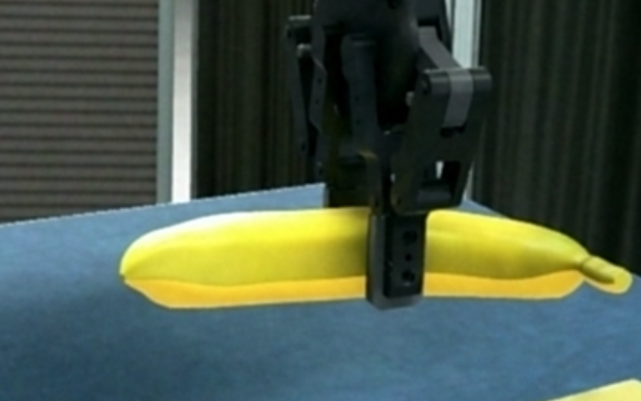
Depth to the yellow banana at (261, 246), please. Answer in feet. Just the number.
1.9
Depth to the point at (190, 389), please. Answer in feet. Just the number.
2.5
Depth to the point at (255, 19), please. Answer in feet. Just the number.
5.2
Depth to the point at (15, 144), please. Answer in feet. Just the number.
5.8
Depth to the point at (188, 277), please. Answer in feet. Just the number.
1.8
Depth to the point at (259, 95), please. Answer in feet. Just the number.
5.2
